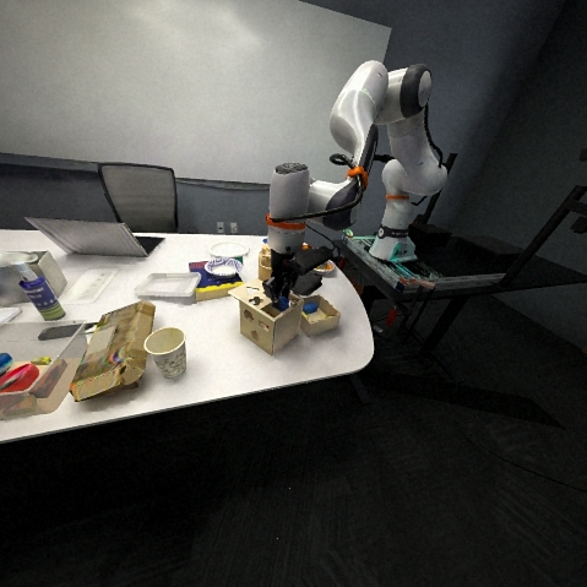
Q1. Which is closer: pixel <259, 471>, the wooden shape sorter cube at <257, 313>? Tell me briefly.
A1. The wooden shape sorter cube at <257, 313> is nearer.

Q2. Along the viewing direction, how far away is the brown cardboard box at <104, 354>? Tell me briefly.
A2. Roughly 536 mm.

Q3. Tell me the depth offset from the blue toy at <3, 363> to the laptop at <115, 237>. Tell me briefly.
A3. Roughly 424 mm farther from the camera.

